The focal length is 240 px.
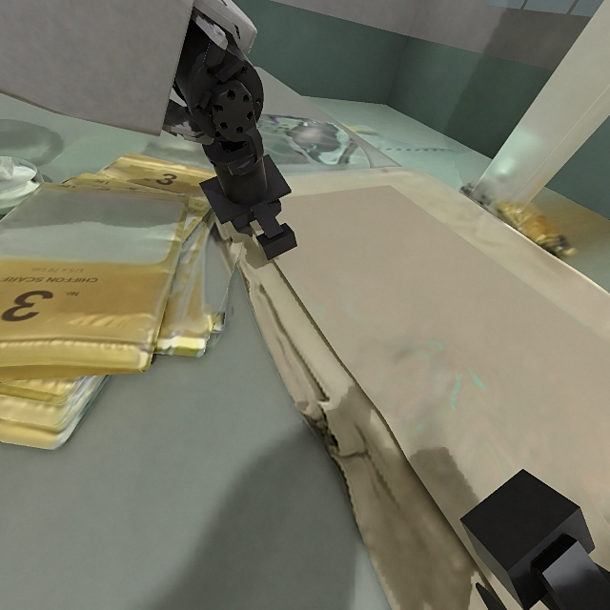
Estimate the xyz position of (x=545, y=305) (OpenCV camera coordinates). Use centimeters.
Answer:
(41.8, 0.1, 41.4)

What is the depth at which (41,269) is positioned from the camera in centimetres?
28.3

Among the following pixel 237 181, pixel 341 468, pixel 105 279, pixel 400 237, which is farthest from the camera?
pixel 400 237

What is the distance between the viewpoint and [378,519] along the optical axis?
0.210 meters

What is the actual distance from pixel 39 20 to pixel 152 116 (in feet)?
0.197

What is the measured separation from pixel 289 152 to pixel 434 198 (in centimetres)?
44.0

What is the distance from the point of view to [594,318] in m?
0.420

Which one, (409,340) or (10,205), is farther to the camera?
(10,205)

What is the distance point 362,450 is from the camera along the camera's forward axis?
234 mm

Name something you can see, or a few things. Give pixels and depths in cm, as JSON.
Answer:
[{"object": "gold bag", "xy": [71, 254], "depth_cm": 30.5}]

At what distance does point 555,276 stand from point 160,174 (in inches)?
32.95

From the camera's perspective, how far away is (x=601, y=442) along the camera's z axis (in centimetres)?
26.3

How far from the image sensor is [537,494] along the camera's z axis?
11.0cm

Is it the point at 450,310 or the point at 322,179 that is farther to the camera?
the point at 322,179

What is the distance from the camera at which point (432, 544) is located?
0.204m

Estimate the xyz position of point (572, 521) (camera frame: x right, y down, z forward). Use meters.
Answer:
(0.112, 0.091, 0.100)

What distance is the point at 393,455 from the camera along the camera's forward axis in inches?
9.22

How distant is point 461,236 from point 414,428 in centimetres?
45.5
